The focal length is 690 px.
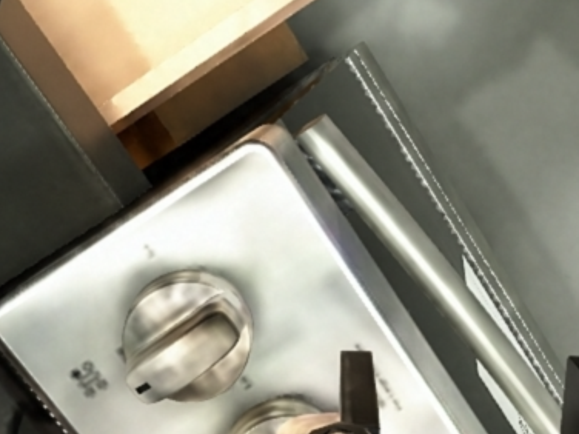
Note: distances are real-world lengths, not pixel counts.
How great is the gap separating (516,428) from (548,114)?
2.233 ft

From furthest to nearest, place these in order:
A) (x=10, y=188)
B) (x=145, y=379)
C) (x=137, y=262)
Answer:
(x=10, y=188)
(x=137, y=262)
(x=145, y=379)

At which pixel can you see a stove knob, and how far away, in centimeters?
[191, 351], 25.1 centimeters

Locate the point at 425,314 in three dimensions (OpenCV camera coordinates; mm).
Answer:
(103, 73, 515)

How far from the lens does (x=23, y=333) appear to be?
287mm

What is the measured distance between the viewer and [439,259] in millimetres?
406

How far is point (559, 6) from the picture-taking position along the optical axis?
3.490 feet

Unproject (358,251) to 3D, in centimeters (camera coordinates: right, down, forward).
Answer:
(3.1, 1.5, 30.6)

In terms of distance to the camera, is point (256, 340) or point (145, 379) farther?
point (256, 340)

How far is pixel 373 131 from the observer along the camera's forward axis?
2.372 feet

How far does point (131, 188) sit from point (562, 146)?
0.94 meters

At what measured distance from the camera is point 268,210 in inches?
11.12

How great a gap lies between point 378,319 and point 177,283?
0.281 ft

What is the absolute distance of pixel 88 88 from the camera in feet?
1.58

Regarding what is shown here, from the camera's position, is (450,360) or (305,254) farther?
(450,360)

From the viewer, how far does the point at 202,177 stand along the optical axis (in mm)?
279

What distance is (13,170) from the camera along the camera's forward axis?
35.2 centimetres

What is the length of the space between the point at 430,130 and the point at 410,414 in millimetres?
914
